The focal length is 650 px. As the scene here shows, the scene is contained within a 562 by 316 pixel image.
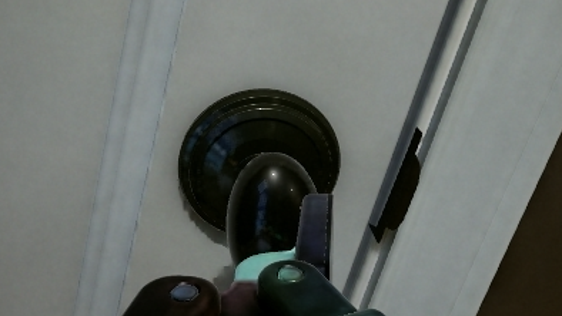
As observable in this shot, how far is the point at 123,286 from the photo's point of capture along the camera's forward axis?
301 mm

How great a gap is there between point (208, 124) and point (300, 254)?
14.2cm

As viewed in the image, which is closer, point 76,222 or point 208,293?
point 208,293

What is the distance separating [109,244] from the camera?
29.5 centimetres

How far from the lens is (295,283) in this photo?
0.377 feet

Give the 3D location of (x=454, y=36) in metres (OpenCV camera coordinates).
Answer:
(0.073, -0.052, 0.271)

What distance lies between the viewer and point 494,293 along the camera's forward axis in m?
0.331

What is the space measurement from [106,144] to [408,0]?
0.138 meters

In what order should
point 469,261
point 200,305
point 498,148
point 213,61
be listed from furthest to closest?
point 469,261, point 498,148, point 213,61, point 200,305

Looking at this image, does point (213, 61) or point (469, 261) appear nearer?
point (213, 61)

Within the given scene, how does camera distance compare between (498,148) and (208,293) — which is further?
(498,148)

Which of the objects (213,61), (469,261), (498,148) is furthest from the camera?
(469,261)

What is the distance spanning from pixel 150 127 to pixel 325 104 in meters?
0.073

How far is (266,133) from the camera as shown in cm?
26.4

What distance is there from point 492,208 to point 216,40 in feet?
0.475

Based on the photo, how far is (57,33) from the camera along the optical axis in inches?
10.23

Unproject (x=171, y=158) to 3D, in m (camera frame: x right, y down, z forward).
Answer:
(-0.045, 0.000, 0.276)

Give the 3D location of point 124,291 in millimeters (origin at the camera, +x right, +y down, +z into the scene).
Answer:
(-70, 60, 301)

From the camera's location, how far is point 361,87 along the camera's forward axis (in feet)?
0.896

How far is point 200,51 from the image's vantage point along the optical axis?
0.259 meters

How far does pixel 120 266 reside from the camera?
0.298 m

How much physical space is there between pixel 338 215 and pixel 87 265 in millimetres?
116

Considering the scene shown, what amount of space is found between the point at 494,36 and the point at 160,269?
0.177 m
